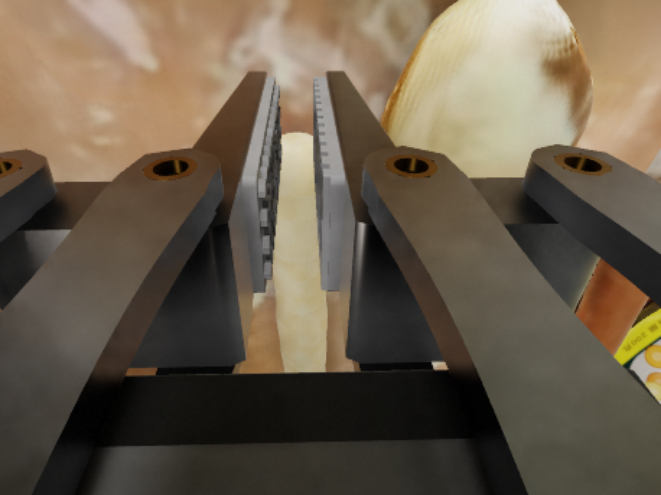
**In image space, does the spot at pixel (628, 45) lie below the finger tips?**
No.

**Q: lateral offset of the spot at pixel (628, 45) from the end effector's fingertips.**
5 inches right.

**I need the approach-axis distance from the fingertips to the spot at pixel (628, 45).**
2 inches.

